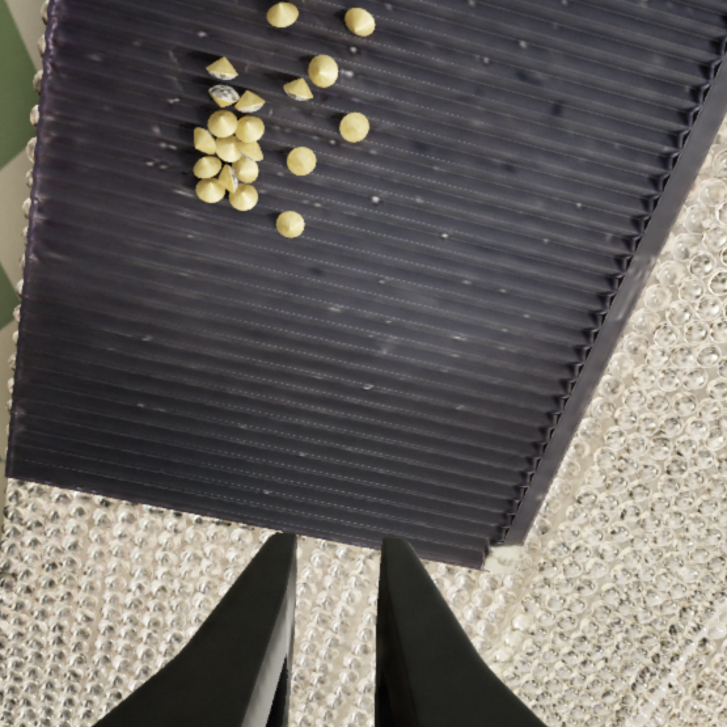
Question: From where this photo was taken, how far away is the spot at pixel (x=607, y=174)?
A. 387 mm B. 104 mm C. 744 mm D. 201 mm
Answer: D. 201 mm

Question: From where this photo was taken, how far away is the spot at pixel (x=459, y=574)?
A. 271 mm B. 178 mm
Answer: A. 271 mm

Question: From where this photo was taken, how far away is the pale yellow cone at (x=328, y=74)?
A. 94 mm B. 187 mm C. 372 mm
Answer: B. 187 mm

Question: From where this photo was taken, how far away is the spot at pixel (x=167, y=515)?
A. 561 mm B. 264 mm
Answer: B. 264 mm

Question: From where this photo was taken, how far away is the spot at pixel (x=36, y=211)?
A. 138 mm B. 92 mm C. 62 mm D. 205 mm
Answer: D. 205 mm

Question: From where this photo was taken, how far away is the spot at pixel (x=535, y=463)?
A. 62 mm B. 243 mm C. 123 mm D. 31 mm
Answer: B. 243 mm

